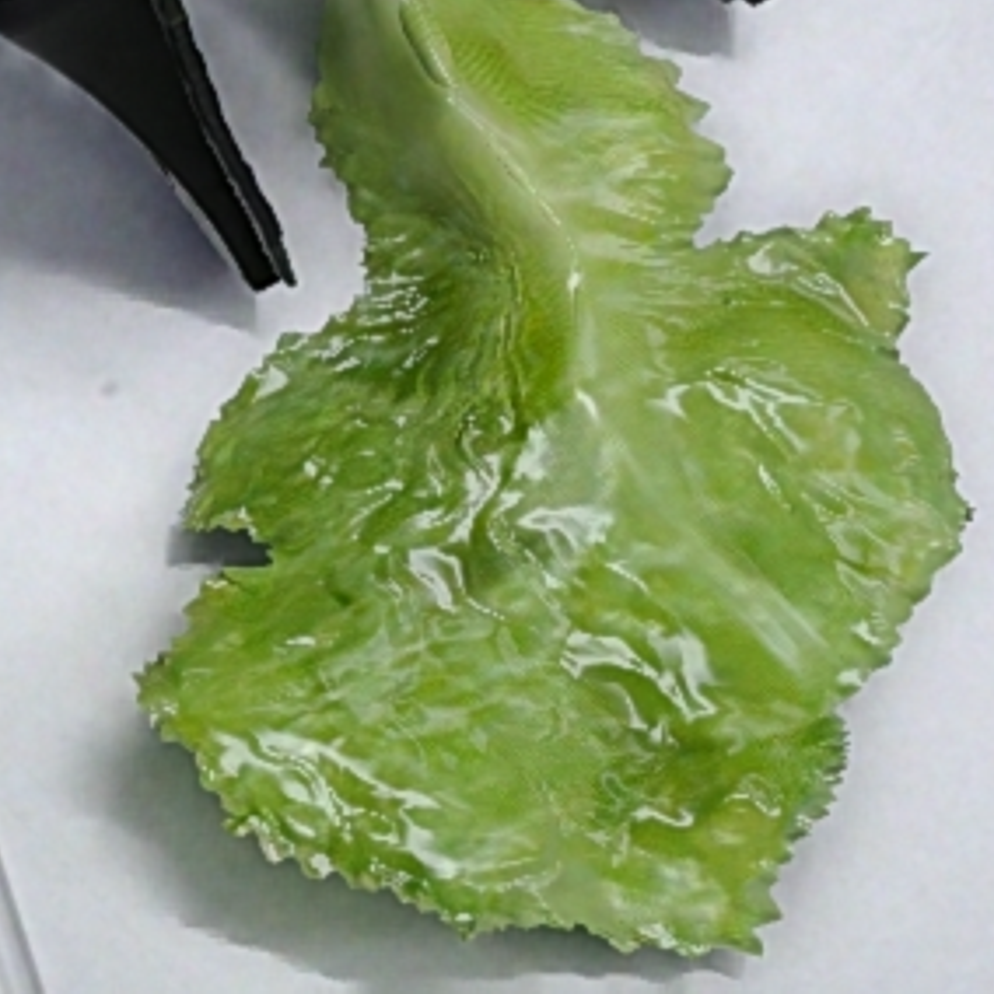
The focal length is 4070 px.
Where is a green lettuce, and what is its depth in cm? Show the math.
Pixel: (726, 488)
Opposite edges: (262, 367), (955, 485)
Apparent span = sqrt((955 - 262)^2 + (485 - 367)^2) = 703 px
Real span: about 10.5 cm
Distance = focal length * real span / apparent span = 4070 * 10.5 / 703 = 60.8 cm
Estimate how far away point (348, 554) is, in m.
0.581
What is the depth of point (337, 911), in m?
0.577
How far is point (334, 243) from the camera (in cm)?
60.9
